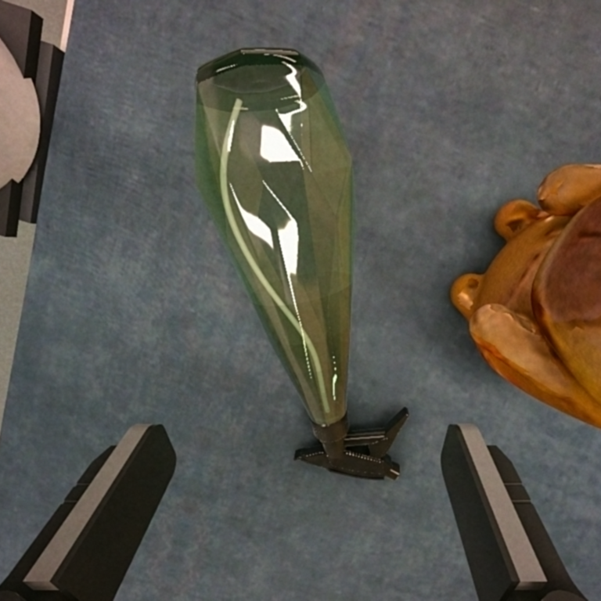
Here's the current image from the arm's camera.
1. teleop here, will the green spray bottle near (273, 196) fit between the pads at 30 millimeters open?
no
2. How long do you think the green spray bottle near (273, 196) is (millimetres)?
roughly 212 millimeters
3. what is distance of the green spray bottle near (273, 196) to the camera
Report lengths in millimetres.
roughly 156 millimeters
